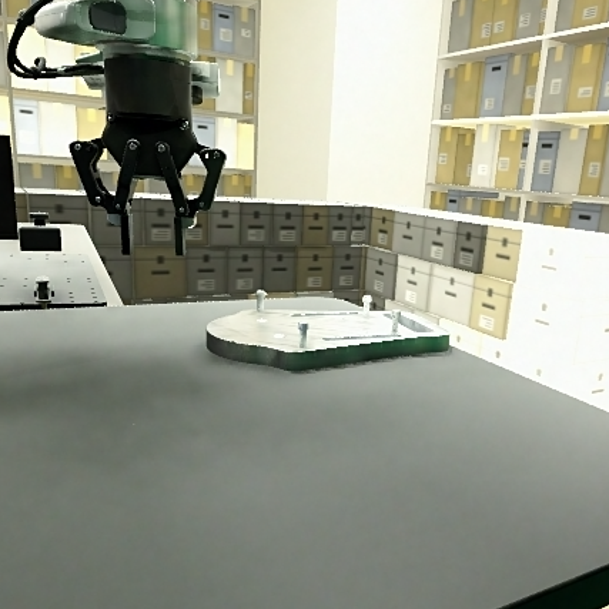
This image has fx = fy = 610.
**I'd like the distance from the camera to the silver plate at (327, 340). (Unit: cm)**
Maybe 66.6 cm.

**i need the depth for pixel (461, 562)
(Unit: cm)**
The depth is 31.1 cm.

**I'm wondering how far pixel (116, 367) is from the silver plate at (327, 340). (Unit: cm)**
It comes to 21.6 cm.

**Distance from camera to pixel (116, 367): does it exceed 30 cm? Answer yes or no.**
Yes

